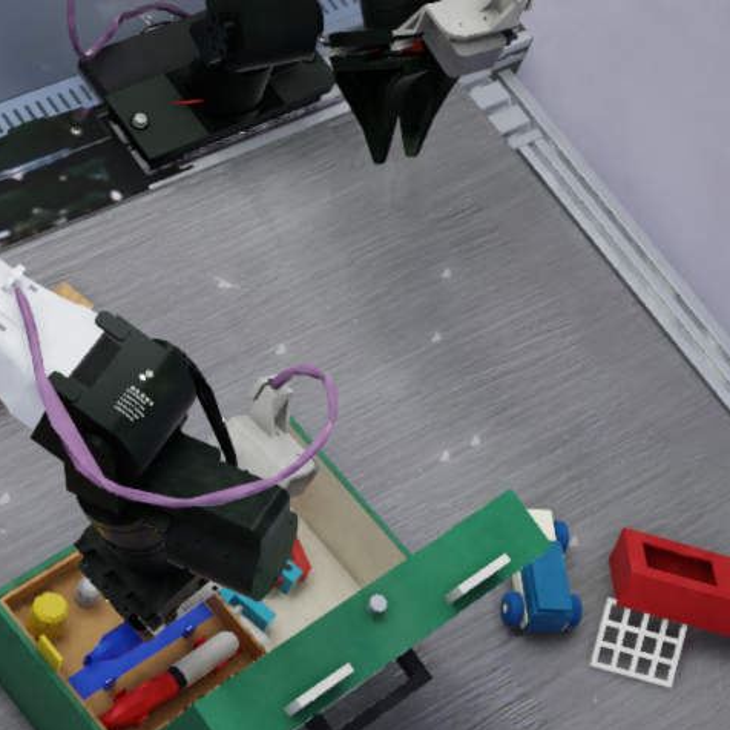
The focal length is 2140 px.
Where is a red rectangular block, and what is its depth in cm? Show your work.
Pixel: (652, 560)
Edges: (647, 680), (684, 544)
Apparent span = √((684 - 647)² + (680 - 544)²) = 141 px
Real span ≈ 11.5 cm
Distance from the camera = focal length · real span / apparent span = 2140 · 11.5 / 141 = 174.5 cm
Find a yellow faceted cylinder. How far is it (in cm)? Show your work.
Pixel: (48, 612)
Edges: (29, 611), (65, 620)
Apparent span = √((65 - 29)² + (620 - 611)²) = 37 px
Real span ≈ 2.6 cm
Distance from the camera = focal length · real span / apparent span = 2140 · 2.6 / 37 = 150.4 cm
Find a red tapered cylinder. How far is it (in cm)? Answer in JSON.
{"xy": [140, 701], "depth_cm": 145.0}
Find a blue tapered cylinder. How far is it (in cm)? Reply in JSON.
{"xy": [117, 640], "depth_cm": 142.2}
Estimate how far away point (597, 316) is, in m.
1.82
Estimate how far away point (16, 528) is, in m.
1.59
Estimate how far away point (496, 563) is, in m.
1.38
